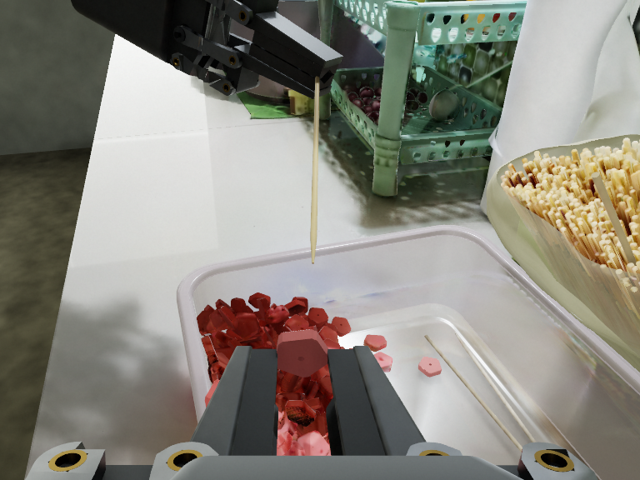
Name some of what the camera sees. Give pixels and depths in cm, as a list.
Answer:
- green mat (274,111): 79.5 cm
- wooden stick (315,171): 22.5 cm
- red hexagonal chunk (305,345): 14.1 cm
- small rounded ball (447,110): 68.0 cm

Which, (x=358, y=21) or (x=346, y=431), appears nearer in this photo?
(x=346, y=431)

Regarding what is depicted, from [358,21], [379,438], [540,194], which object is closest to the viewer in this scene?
[379,438]

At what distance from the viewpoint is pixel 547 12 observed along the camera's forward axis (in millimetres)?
435

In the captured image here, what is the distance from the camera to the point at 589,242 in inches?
8.89

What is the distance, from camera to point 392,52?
491mm

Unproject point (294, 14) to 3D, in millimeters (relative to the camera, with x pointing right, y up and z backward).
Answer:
(-37, 324, -727)

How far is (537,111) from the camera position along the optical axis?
0.470 metres

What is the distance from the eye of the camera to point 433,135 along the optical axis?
1.790 ft

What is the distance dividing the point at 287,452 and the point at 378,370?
146 mm

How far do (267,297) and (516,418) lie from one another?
0.177 metres

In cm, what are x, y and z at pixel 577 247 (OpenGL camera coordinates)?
(11.1, -0.3, -22.5)

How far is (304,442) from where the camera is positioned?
257 millimetres

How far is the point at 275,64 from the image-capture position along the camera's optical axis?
32.3 cm

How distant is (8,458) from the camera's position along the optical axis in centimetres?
109.6

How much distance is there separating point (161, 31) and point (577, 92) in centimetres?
34.9

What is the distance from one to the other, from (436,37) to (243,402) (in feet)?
1.657

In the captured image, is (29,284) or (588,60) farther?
(29,284)
